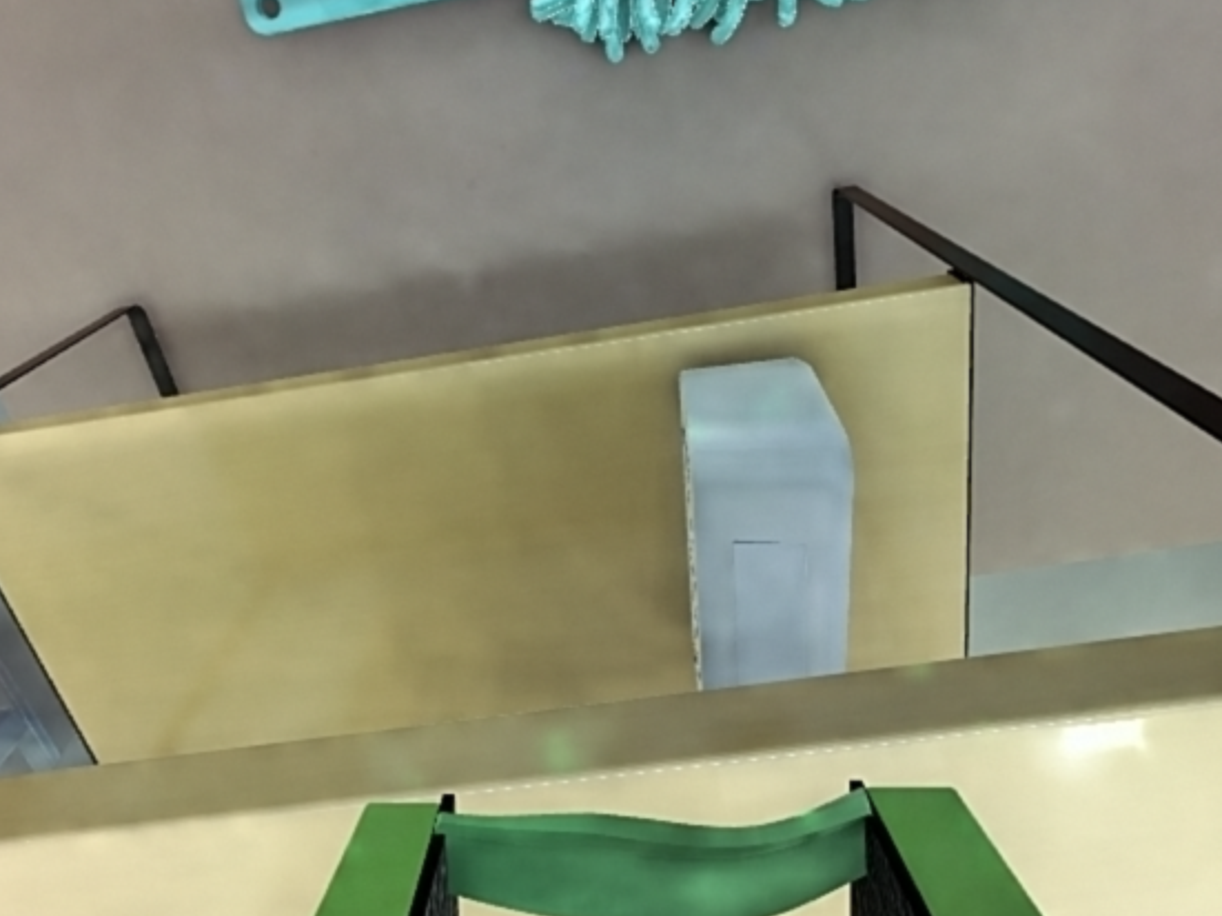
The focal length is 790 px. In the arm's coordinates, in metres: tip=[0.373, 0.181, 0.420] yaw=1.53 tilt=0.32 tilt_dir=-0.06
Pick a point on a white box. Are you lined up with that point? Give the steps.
White box: at (735, 438)
Where the gripper would land: (606, 175)
Gap right in the picture ≈ 0.036 m
Gap up in the picture ≈ -0.039 m
Picture right, in the arm's axes = (cos(yaw), sin(yaw)) = (cos(1.53), sin(1.53)) = (0.041, 0.999)
Picture up, in the arm's axes = (-sin(yaw), cos(yaw)) = (-0.999, 0.041)
Move = gap right * picture right + gap up * picture up = 0.036 * (0.041, 0.999) + (-0.039) * (-0.999, 0.041) = (0.040, 0.034) m
Goal = tip + move = (0.373, 0.181) + (0.040, 0.034) = (0.413, 0.215) m
Distance to move = sqrt(0.040^2 + 0.034^2) = 0.052 m
Lined up (within 0.02 m)? 0.052 >= 0.02, so no
